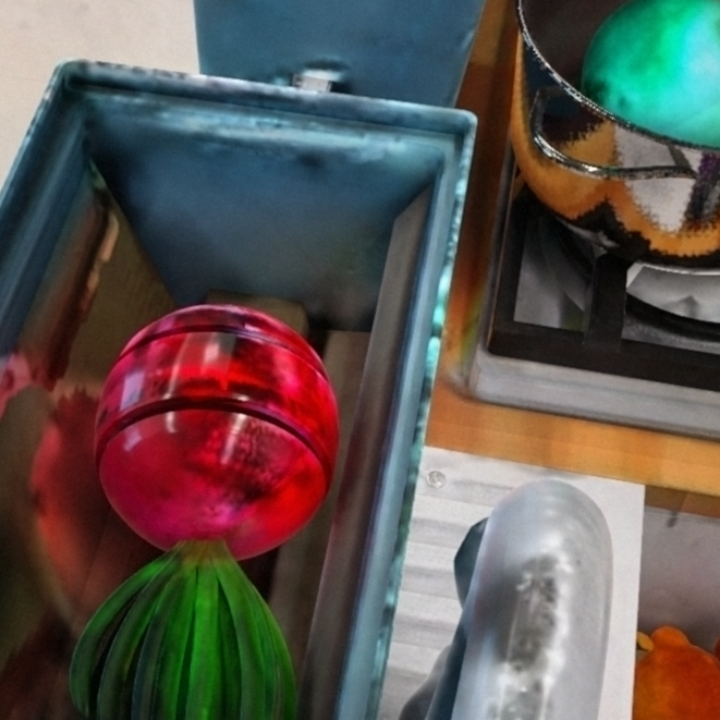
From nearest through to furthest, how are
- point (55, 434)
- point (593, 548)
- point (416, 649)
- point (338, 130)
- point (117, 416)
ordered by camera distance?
point (593, 548) → point (117, 416) → point (55, 434) → point (338, 130) → point (416, 649)

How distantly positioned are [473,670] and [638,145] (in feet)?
0.955

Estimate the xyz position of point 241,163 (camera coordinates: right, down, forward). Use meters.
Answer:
(-0.028, -0.046, 0.373)

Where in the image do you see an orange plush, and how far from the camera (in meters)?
(703, 693), 0.516 meters

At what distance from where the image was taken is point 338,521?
0.313 meters

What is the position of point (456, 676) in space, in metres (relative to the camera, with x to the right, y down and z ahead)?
(0.018, 0.060, 0.294)

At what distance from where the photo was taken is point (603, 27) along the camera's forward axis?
48.6cm

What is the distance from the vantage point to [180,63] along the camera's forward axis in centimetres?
153.7

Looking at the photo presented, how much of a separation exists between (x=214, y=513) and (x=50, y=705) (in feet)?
0.206

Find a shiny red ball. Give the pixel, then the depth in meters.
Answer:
(232, 441), 0.296 meters

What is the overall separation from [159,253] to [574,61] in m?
0.237

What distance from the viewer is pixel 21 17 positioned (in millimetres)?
1567

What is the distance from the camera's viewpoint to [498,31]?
2.163 feet

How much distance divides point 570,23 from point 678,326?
0.123 m

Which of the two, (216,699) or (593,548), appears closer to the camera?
(593,548)

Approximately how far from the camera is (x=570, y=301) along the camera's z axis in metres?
0.541

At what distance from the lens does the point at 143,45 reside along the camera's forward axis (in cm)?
155.2

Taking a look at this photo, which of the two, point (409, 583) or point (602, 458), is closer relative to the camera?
point (409, 583)

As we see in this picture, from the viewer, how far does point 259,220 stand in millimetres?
384
